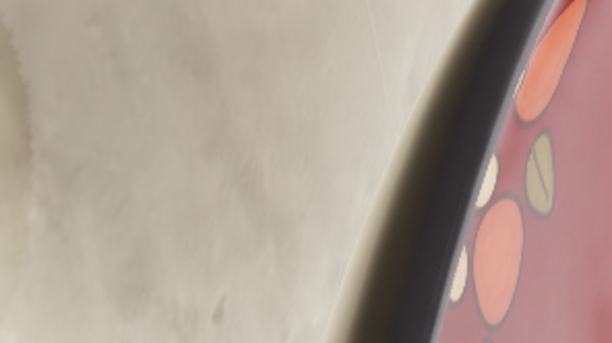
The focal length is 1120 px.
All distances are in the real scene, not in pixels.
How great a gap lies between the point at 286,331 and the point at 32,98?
9.4 cm

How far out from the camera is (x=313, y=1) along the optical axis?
218mm

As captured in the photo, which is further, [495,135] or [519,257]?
[519,257]

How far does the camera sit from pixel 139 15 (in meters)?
0.172

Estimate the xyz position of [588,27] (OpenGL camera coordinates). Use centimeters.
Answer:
(3.1, 1.6, -12.9)

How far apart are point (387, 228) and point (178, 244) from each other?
0.121m

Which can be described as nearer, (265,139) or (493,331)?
(493,331)

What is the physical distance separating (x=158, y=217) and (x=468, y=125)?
116 millimetres

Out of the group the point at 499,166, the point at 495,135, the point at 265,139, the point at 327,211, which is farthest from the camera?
the point at 327,211

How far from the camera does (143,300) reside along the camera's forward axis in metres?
0.184

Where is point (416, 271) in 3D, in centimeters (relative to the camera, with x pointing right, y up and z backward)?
(0.7, -0.6, -7.0)

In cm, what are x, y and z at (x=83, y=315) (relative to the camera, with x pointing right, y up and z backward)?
(-3.4, -2.2, -17.1)

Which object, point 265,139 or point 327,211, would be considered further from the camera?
point 327,211

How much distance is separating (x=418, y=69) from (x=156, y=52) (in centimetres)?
10.3

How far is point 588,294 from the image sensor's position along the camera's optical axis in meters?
0.154

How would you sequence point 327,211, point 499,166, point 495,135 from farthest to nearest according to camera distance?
point 327,211
point 499,166
point 495,135

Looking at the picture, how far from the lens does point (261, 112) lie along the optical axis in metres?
0.208

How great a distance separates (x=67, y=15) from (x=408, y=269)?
100mm

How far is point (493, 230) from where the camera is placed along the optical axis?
4.72 inches

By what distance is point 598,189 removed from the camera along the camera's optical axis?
0.152 m

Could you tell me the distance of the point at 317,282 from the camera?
238 mm

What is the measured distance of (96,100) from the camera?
16.6 centimetres

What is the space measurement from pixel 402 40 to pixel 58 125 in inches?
4.51
